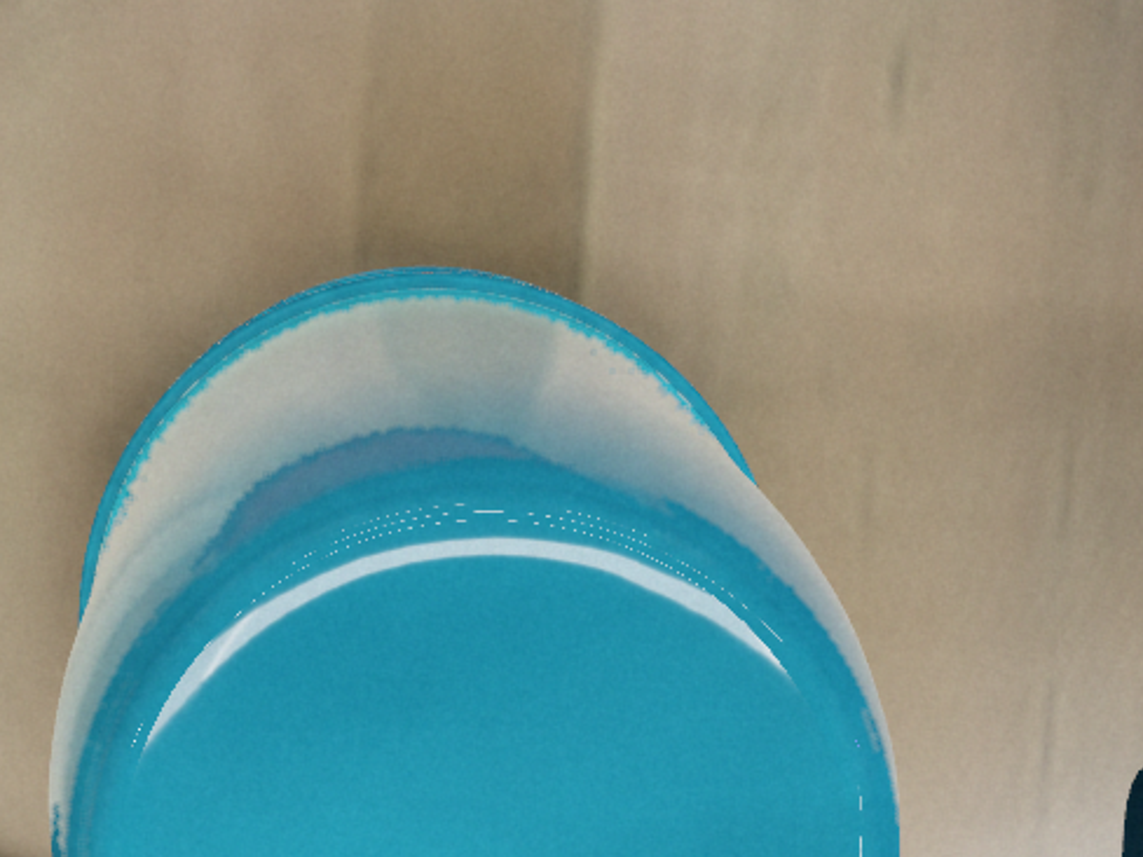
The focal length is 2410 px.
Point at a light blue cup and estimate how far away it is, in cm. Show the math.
Pixel: (483, 577)
Endpoints: (49, 768), (894, 768)
Size in pixels = 894 - 49 = 845 px
Actual size ≈ 5.2 cm
Distance = focal length · actual size / size in pixels = 2410 · 5.2 / 845 = 14.8 cm
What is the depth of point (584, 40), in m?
0.272
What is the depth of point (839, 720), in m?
0.146
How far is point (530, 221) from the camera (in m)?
0.274
